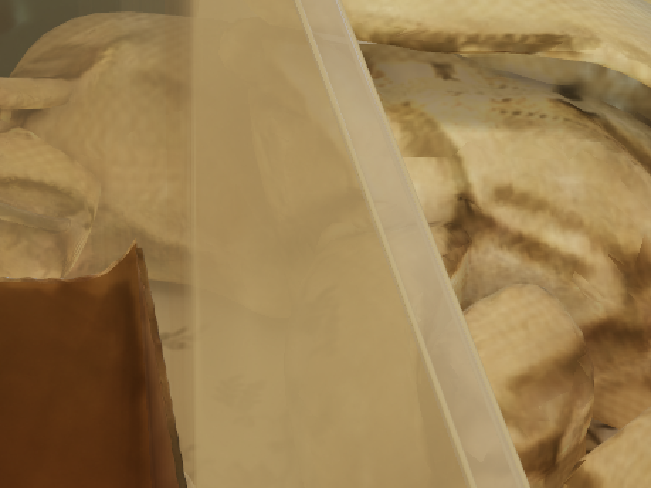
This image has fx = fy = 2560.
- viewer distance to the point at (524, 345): 0.788 m
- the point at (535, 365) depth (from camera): 0.783 m
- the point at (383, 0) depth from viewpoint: 0.760 m
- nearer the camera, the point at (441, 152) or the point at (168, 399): the point at (168, 399)
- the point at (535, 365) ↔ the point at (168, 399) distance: 0.144 m
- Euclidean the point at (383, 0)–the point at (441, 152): 0.058 m
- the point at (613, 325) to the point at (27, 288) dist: 0.191 m
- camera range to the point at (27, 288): 0.746 m
